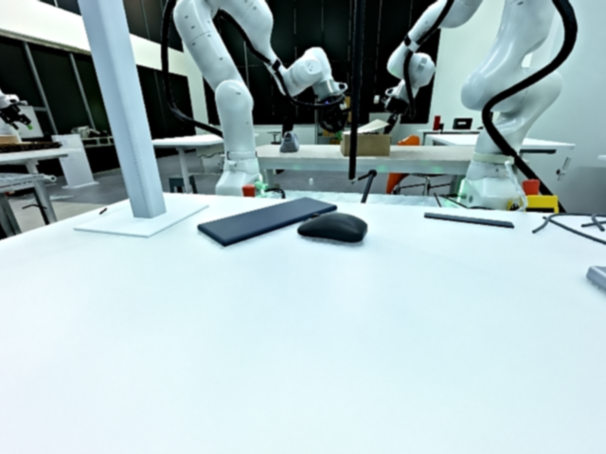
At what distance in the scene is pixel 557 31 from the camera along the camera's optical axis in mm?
1785

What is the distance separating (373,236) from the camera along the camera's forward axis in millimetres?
436

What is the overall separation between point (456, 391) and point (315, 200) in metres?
0.448

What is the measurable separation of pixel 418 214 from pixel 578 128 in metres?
2.350

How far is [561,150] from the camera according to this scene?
6.596ft

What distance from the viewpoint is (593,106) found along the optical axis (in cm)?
187.9

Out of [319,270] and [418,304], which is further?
[319,270]

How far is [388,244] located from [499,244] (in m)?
0.164

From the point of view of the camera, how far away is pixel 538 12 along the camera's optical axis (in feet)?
2.080

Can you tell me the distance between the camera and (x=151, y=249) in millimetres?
407

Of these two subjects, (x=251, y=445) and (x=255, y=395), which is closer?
(x=251, y=445)

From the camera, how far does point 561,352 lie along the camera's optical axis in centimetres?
21.6

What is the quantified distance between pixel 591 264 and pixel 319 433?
1.342 ft

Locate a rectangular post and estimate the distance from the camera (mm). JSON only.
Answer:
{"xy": [116, 49], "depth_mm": 427}

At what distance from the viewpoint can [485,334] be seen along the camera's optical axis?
23.6cm

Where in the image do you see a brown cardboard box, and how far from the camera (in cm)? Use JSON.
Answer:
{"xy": [365, 145], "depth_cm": 109.4}

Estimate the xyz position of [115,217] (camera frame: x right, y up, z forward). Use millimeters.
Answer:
(-364, 19, 532)

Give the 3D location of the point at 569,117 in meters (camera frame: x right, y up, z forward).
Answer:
(1.911, 0.781, 1.931)

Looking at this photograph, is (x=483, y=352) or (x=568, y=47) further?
(x=568, y=47)
